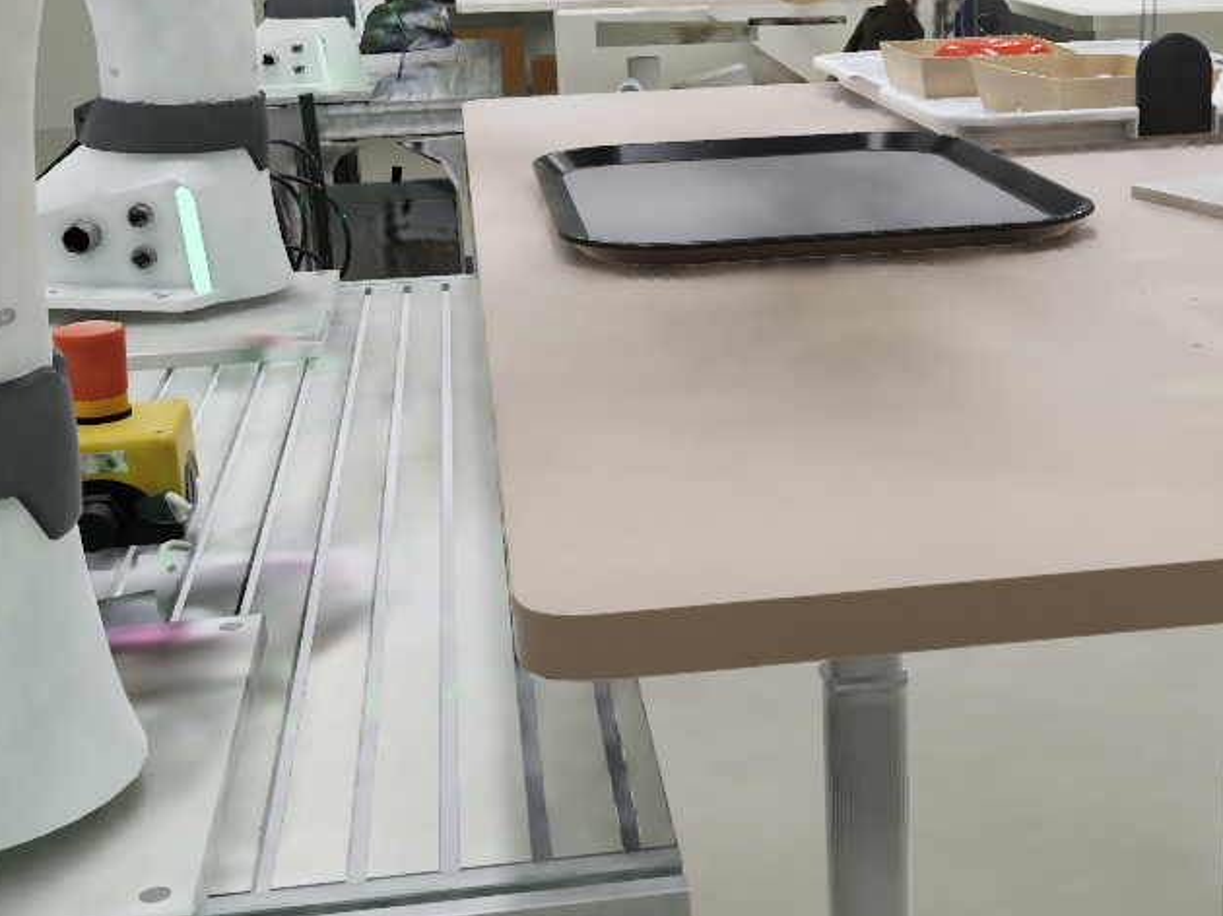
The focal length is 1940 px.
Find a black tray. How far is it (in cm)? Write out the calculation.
Position in the image: (701, 220)
Edges: (547, 210), (1057, 183)
Apparent size = √((1057 − 547)² + (210 − 183)²) = 511 px
Real size ≈ 27.1 cm
Depth = focal length × real size ÷ apparent size = 1940 × 27.1 ÷ 511 = 102.9 cm
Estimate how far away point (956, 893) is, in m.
2.12
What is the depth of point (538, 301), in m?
0.85
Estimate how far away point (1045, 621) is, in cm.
51.4
